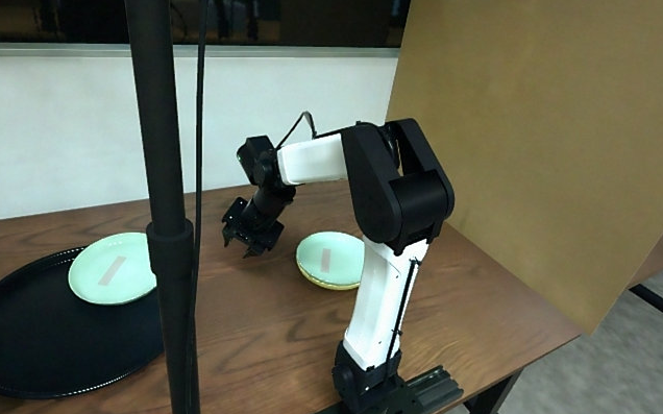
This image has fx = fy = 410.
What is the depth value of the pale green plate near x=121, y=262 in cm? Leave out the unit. 85.8
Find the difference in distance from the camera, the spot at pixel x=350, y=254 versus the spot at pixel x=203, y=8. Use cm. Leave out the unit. 78.8
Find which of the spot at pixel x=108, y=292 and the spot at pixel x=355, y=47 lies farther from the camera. spot at pixel x=355, y=47
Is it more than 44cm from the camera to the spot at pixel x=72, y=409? yes
